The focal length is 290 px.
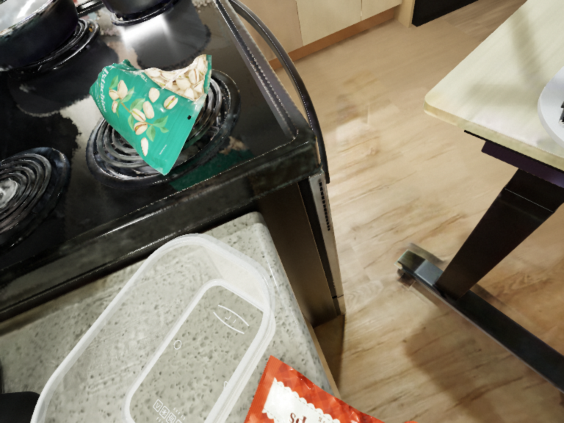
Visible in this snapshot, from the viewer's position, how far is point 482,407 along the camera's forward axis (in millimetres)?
871

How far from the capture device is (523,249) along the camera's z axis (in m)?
1.072

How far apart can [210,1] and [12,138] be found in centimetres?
44.1

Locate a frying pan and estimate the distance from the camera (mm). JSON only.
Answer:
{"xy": [23, 39], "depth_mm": 538}

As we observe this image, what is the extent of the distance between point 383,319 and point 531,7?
933 millimetres

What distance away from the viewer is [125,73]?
0.352 metres

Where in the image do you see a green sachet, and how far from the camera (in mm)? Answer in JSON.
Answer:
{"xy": [160, 95], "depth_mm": 343}

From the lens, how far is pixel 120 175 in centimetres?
37.9

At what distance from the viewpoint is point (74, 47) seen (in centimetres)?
60.3

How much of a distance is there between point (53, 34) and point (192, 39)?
0.301 metres

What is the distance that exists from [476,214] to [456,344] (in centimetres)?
53.0

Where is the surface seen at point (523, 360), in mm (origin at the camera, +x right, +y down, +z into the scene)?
(693, 427, 825)

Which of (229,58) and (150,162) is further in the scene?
(229,58)

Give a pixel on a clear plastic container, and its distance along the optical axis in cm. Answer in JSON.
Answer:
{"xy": [216, 378], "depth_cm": 26.9}

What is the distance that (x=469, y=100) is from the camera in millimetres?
420

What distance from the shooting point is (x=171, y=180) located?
1.136 ft

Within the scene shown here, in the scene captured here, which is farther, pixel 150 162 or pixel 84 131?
pixel 84 131

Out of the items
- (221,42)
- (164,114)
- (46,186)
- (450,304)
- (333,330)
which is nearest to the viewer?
(164,114)

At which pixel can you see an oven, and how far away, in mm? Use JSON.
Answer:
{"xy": [316, 199], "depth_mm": 399}

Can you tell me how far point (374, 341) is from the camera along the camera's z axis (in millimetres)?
1022

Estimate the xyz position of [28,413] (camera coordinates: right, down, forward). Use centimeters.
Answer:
(-22.0, 17.5, 24.9)
